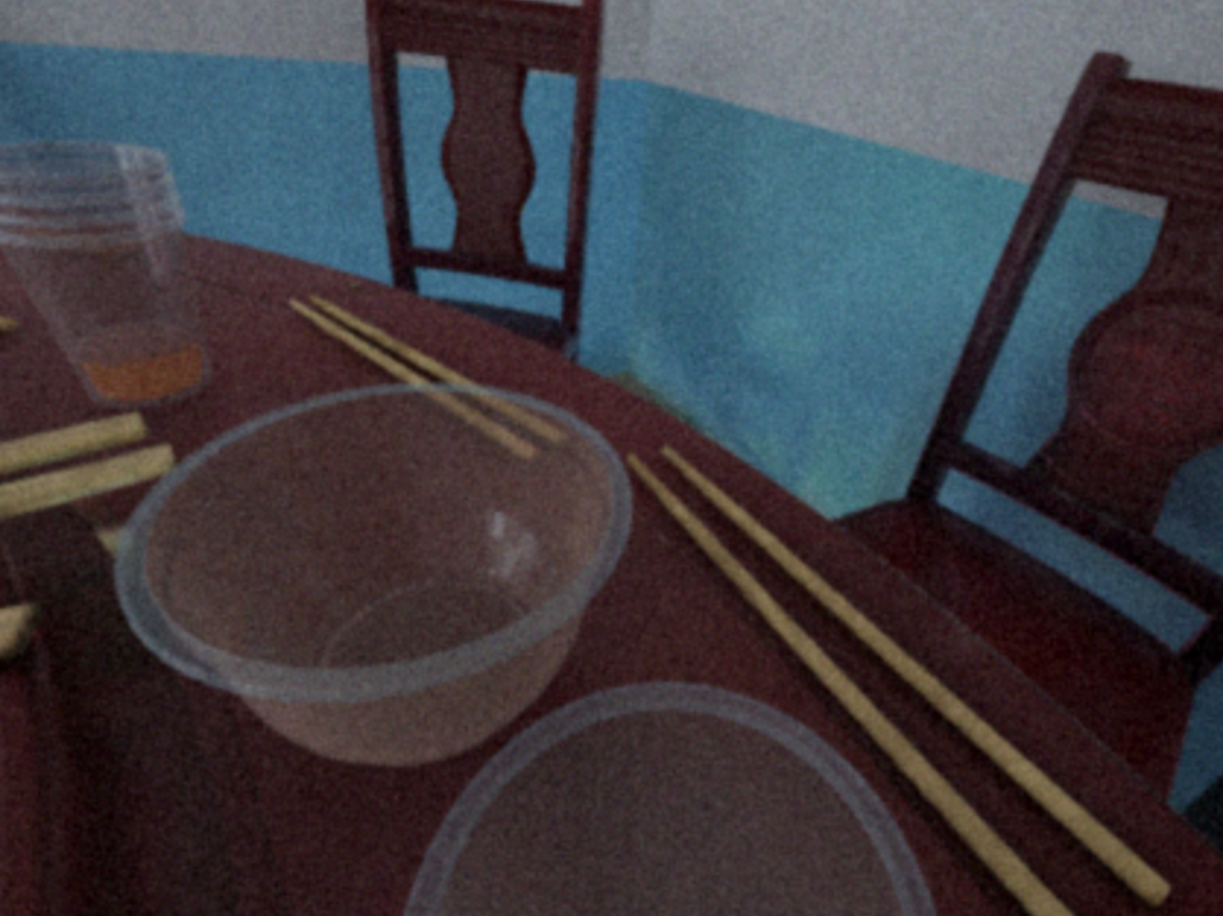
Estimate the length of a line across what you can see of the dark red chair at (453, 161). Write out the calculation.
Real size ≈ 38.8 cm
Opposite edges: (377, 156), (590, 172)
Size in pixels = sqrt((590 - 377)^2 + (172 - 156)^2) = 214 px
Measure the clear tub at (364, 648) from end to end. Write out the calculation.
Real size ≈ 11.3 cm
Opposite edges: (210, 440), (564, 659)
Size in pixels = sqrt((564 - 210)^2 + (659 - 440)^2) = 416 px
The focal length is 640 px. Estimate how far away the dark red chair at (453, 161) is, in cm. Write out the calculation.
Distance = focal length * real size / size in pixels = 640 * 38.8 / 214 = 116.0 cm
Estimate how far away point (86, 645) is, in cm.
19.6
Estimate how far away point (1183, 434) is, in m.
0.670
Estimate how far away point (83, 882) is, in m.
0.147
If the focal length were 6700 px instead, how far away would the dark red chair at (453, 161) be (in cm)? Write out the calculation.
Distance = focal length * real size / size in pixels = 6700 * 38.8 / 214 = 1214.8 cm
